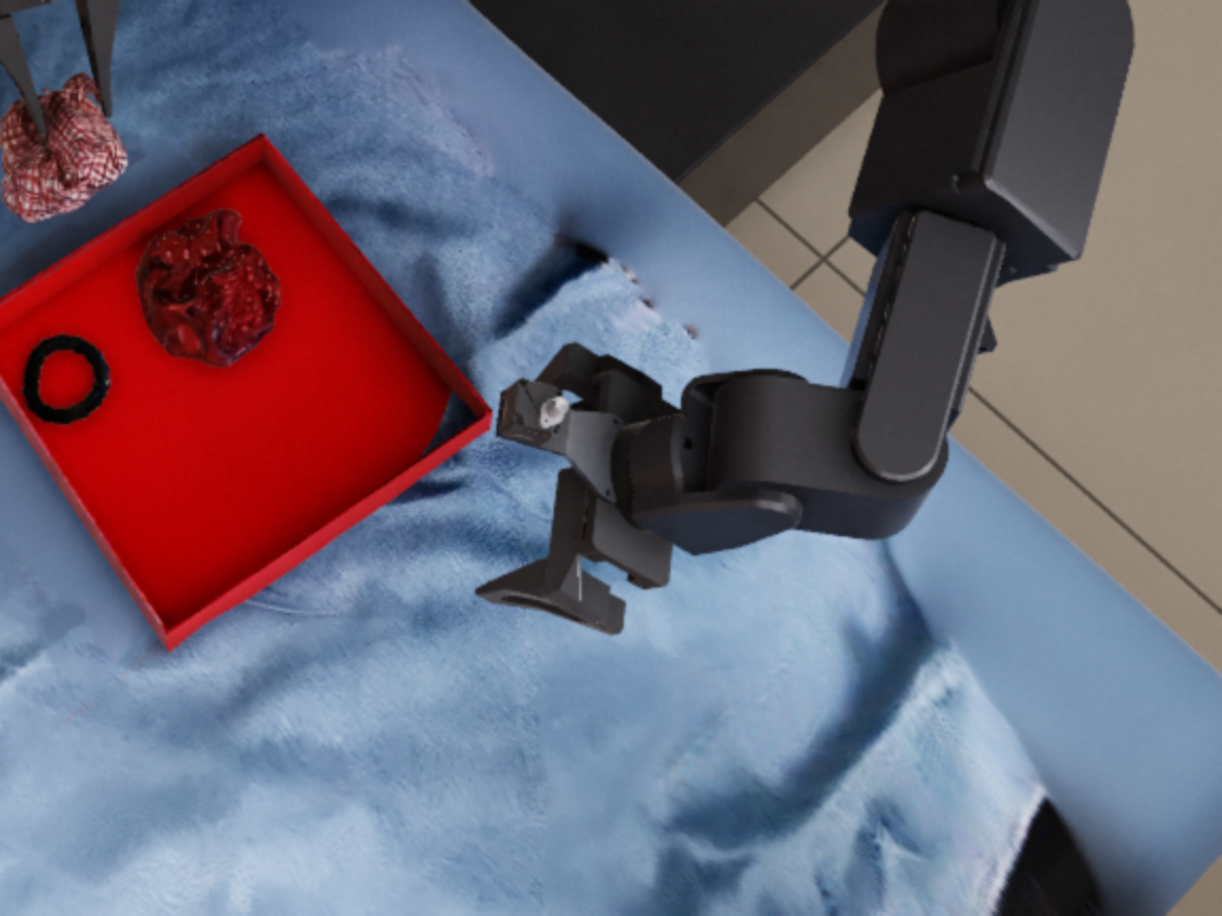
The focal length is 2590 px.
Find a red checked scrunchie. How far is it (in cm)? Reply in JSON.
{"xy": [35, 166], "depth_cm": 150.2}
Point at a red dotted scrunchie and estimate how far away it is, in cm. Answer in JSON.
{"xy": [187, 276], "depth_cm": 160.8}
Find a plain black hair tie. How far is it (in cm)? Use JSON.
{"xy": [45, 346], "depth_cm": 160.2}
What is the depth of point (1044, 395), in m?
2.170
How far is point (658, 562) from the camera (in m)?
1.358
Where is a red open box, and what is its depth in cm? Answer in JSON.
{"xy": [223, 454], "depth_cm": 159.2}
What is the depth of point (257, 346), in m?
1.621
